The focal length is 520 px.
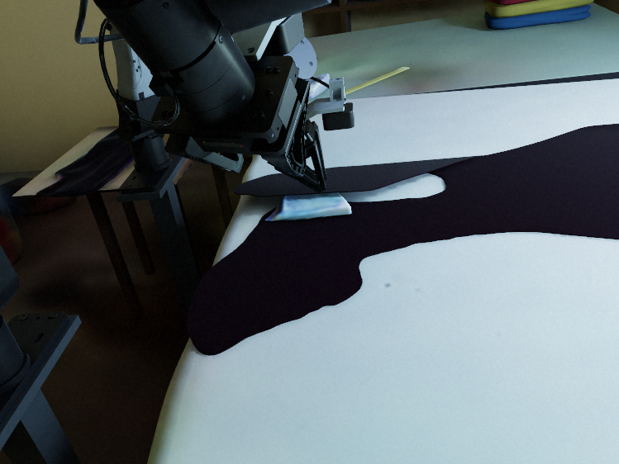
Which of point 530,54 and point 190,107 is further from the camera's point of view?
point 530,54

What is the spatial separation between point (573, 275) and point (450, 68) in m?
0.958

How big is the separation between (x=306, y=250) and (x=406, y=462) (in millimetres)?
340

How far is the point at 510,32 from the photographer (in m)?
1.661

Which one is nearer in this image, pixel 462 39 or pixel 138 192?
pixel 138 192

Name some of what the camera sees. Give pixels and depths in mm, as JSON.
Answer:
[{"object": "rectangular furniture", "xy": [106, 222], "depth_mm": 1800}, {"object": "black cloth", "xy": [91, 173], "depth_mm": 1571}]

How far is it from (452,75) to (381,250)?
84.3 cm

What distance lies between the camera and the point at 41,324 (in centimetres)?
57.4

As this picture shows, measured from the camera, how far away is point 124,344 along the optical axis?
1.893m

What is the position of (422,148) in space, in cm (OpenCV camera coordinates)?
(20.7, -15.3, 96.7)

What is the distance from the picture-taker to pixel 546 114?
3.423 feet

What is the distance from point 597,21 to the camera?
1.604 m

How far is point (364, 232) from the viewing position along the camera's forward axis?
0.724 meters

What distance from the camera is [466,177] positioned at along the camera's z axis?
2.743ft

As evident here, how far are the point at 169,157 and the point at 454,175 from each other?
0.518m

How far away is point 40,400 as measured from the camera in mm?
544

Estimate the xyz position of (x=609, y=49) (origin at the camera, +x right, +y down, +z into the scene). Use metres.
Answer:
(0.745, -0.454, 1.341)

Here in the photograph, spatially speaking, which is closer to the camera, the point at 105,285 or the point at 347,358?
the point at 347,358
